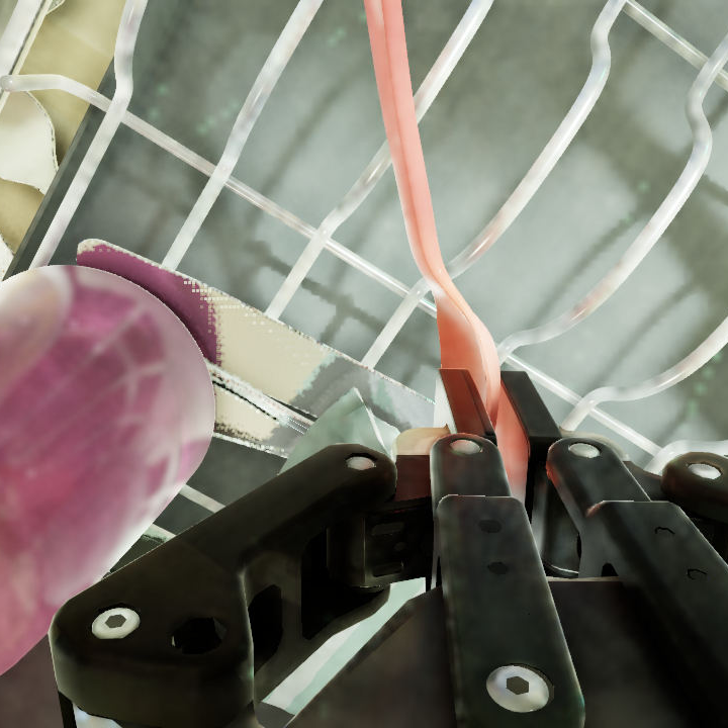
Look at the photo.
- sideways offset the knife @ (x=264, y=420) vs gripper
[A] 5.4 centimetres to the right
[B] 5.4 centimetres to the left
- [B]
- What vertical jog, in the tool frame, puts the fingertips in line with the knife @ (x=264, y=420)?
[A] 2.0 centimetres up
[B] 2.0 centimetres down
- [B]
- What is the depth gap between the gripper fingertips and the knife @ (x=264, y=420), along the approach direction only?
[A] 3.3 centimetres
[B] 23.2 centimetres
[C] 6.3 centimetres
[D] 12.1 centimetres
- [A]
